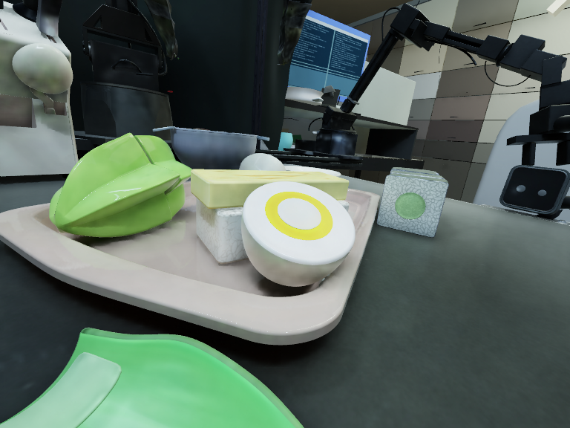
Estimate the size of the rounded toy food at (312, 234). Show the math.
Real size ≈ 3.7 cm
Endpoints: (241, 234), (355, 234)
Apparent size = 355 − 241 = 114 px
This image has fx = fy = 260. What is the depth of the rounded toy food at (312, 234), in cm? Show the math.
Depth = focal length × real size ÷ apparent size = 260 × 3.7 ÷ 114 = 8.4 cm
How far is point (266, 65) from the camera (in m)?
0.723
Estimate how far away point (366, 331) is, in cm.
7.8
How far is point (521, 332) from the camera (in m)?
0.084
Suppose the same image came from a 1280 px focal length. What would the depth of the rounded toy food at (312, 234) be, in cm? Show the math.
Depth = focal length × real size ÷ apparent size = 1280 × 3.7 ÷ 114 = 41.5 cm
